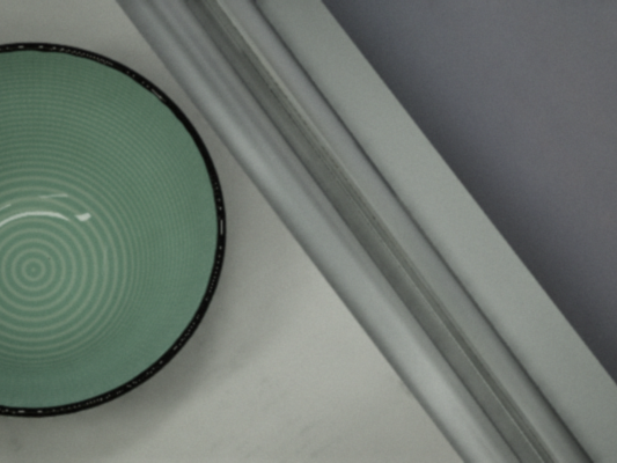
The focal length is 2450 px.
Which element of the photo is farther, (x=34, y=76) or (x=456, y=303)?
(x=456, y=303)

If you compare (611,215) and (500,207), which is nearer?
(611,215)

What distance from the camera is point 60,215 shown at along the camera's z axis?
2.553ft

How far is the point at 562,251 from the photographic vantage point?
2.558ft

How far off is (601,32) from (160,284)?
0.178 meters

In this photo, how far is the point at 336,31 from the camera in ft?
2.739

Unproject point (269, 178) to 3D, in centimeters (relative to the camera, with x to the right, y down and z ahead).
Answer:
(-1.3, -1.7, 81.1)

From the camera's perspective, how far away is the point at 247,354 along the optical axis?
0.777 meters

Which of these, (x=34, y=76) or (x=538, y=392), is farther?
(x=538, y=392)

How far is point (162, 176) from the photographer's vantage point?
75.5 centimetres

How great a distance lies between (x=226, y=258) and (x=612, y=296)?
12.4 centimetres

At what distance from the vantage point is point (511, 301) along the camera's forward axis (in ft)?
2.681

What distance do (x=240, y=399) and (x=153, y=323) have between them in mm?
45

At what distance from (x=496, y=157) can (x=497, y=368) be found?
2.84 inches

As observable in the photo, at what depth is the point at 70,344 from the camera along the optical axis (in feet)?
2.510

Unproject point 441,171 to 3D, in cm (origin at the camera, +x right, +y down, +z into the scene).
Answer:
(4.5, -2.0, 82.6)

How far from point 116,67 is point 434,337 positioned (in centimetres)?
15.2

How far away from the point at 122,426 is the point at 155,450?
0.043 feet

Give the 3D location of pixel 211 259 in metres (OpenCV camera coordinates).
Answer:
(-0.029, 0.008, 0.728)

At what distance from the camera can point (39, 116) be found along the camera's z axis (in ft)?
2.494

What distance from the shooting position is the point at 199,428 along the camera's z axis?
769 millimetres
